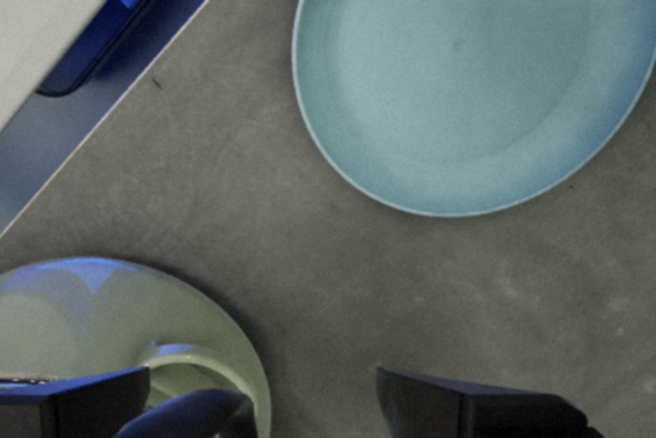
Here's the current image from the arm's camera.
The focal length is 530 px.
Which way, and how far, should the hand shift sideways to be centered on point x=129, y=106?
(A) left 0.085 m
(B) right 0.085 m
A
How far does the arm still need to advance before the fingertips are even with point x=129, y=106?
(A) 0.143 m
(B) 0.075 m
A
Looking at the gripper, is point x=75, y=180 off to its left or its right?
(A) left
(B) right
A
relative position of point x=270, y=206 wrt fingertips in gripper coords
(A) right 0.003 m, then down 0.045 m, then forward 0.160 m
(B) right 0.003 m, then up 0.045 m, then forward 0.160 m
B
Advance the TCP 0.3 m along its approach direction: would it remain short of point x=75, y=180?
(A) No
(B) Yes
A
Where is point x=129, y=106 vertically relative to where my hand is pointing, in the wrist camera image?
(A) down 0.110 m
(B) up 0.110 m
B
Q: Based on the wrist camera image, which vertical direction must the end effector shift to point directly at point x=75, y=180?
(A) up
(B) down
A
